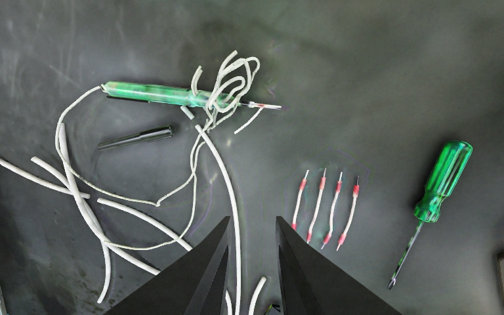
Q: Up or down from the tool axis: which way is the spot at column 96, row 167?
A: In the tool frame, pointing straight at the spot at column 96, row 167 requires the gripper to move down.
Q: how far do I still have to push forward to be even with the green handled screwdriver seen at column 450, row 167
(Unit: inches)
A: About 1.8 inches, forward only.
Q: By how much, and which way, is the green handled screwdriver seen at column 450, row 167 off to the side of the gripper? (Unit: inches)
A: Should be 5.7 inches to the right.
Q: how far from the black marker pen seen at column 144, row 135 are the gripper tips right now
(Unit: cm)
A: 12.8 centimetres away.
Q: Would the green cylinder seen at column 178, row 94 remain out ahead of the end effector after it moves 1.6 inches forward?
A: yes
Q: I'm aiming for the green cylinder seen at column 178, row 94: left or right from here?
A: Left, judging by the image.
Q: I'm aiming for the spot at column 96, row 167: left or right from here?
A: I'd say left.
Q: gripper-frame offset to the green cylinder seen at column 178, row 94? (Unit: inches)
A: You'd move 2.4 inches to the left, 2.4 inches up and 3.1 inches forward.
